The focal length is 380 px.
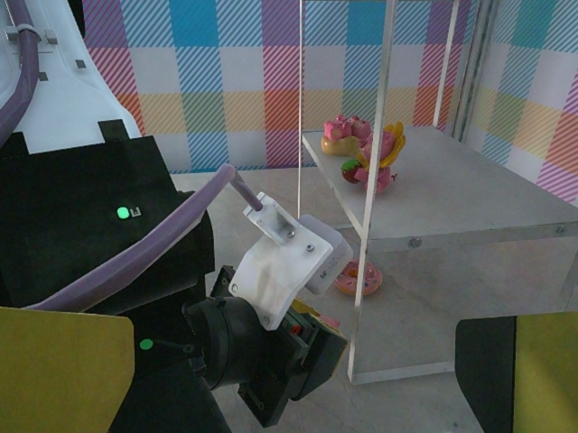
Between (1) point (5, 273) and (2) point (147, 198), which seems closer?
(1) point (5, 273)

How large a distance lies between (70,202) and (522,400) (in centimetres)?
14.9

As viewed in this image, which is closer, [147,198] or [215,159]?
[147,198]

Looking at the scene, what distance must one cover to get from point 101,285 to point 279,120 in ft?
2.64

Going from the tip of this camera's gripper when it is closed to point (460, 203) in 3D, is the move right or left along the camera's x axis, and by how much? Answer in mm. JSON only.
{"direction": "right", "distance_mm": 151}

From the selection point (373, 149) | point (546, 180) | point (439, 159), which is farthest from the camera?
point (546, 180)

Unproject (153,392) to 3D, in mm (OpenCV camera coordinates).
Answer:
(-53, 69, 148)

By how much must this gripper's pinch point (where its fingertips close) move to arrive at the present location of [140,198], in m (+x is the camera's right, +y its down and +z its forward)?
(-0.062, -0.037, 0.068)

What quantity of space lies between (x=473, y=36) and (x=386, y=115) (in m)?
0.24

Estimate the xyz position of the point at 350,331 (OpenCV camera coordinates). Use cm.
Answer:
(6.9, 12.8, 41.7)

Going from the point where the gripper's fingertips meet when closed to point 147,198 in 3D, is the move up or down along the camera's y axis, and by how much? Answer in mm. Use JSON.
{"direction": "up", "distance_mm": 37}

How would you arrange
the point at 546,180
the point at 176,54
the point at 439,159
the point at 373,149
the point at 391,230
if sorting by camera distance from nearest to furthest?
the point at 373,149
the point at 391,230
the point at 439,159
the point at 546,180
the point at 176,54

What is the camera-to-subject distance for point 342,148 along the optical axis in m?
0.44

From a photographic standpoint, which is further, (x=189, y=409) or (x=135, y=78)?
(x=135, y=78)

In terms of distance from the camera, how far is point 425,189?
1.187 feet

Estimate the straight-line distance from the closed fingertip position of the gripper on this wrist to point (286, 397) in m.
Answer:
0.17

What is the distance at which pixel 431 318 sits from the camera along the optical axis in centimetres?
43.4

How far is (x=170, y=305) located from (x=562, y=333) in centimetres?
16.4

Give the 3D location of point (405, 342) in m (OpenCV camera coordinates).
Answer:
(0.125, 0.135, 0.403)

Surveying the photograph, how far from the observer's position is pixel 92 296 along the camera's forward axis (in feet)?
0.25

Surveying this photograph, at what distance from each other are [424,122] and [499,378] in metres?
0.91

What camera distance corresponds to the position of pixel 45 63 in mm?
165

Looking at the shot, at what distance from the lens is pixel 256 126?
846 millimetres

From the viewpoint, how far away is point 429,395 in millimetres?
348

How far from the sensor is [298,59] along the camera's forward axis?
791 mm

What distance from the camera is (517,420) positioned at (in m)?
0.06

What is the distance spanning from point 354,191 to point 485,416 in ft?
0.97
